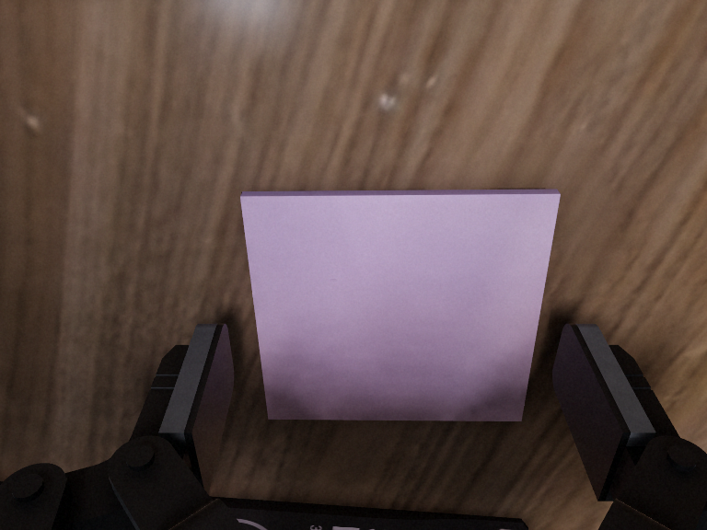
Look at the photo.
Input: Find the depth of the spot at (628, 341).
Output: 0.170 m
Input: How far do you reckon the purple sticky note at (463, 313) is from the spot at (399, 142)?
Output: 0.051 m
Input: Does the camera see the purple sticky note at (463, 313) from a shorter distance than the spot at (399, 142)? True or false?
Output: false
Input: how far between the spot at (428, 180) and the spot at (628, 341)
Output: 0.079 m
Input: Tell me how far it is between the spot at (199, 225) and the spot at (295, 284).
Output: 0.028 m
Input: Check if the spot at (642, 121) is closer to camera than the spot at (510, 319). True or false?
Output: true
Input: How much distance separates the camera from the spot at (199, 225)?
Output: 0.149 m
